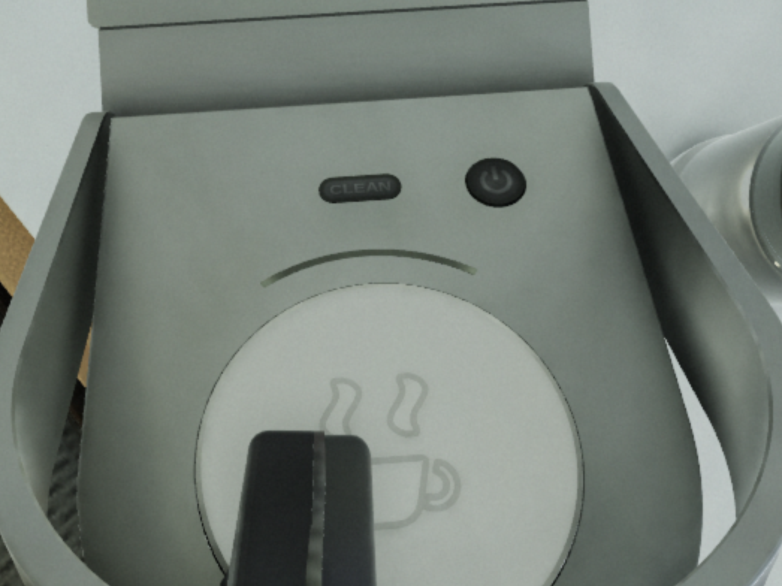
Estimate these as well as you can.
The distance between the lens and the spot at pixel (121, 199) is 165 millimeters.
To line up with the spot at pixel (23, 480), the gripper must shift left.
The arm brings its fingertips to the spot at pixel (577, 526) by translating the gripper 40 millimeters right, 28 millimeters down and 37 millimeters forward.
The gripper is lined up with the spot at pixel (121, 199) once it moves 38 millimeters left and 12 millimeters up.
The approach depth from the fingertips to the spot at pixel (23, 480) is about 14 millimeters.
